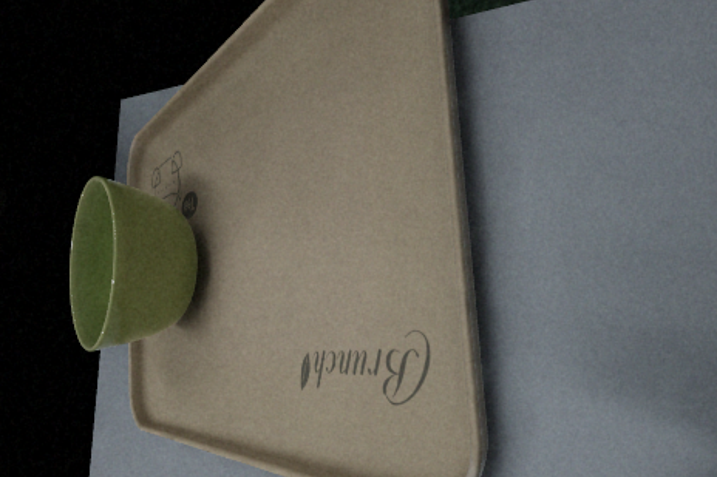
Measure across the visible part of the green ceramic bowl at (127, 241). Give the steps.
Actual span ≈ 10.6 cm
Opposite edges: (133, 187), (133, 341)
Span in the image = 341 - 187 = 154 px
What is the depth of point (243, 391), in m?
0.296
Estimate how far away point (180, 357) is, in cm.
36.9
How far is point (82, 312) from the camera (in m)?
0.356
